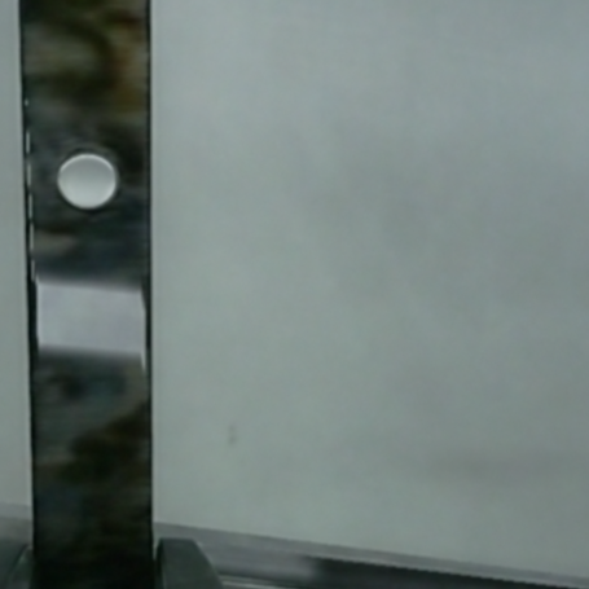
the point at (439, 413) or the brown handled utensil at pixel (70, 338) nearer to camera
The brown handled utensil at pixel (70, 338).
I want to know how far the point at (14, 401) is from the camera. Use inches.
I'd estimate 9.1 inches.
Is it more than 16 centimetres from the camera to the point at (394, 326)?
Yes.
